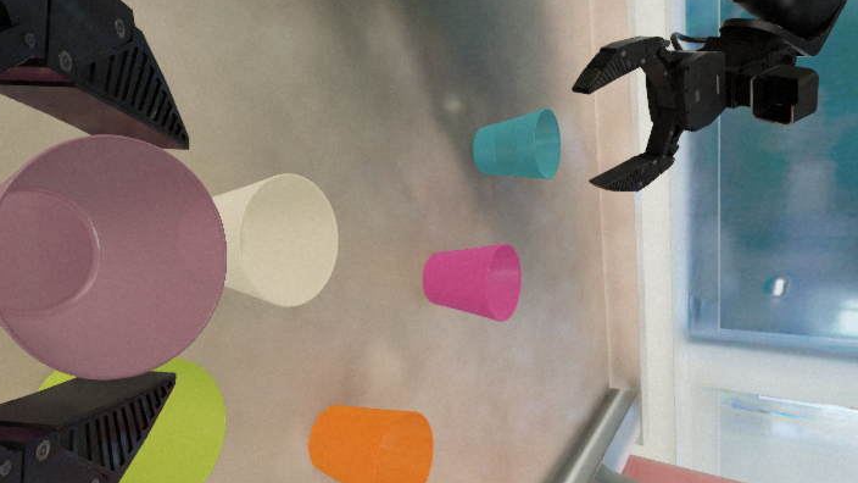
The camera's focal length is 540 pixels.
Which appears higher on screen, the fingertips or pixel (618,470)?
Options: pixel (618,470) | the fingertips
the fingertips

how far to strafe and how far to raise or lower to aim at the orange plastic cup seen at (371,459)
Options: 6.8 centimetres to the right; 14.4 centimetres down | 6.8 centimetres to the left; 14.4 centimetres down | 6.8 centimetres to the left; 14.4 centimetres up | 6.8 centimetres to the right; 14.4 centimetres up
6.8 centimetres to the right; 14.4 centimetres down

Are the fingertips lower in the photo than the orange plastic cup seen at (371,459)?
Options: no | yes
no

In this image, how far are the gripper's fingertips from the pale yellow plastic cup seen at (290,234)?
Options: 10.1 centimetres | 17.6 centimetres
17.6 centimetres

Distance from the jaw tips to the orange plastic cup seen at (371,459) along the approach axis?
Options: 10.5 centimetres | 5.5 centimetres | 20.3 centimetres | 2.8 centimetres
20.3 centimetres

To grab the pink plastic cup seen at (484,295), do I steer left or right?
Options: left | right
right

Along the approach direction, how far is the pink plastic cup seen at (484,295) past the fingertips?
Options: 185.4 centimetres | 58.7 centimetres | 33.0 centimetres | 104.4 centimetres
33.0 centimetres

